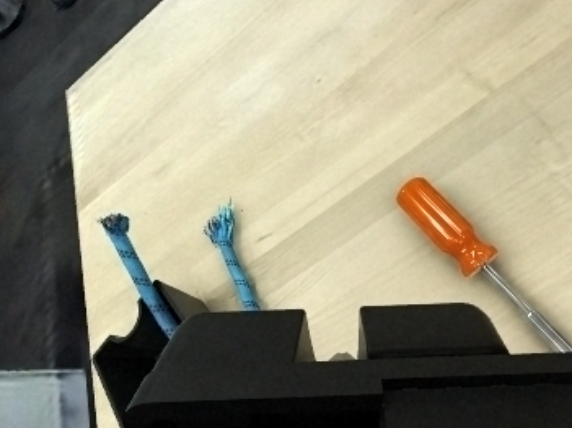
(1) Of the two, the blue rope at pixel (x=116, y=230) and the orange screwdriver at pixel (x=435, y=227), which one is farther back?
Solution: The blue rope, I'd say.
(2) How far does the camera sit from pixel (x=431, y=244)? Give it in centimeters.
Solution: Around 25.5 centimeters.
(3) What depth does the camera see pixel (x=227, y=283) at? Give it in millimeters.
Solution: Maybe 354 millimeters.
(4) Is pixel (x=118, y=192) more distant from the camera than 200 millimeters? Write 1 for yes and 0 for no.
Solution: 1
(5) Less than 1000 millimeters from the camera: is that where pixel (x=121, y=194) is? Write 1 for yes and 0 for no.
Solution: 1
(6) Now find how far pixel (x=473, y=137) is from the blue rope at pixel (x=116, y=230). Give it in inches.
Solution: Best guess: 12.3 inches.
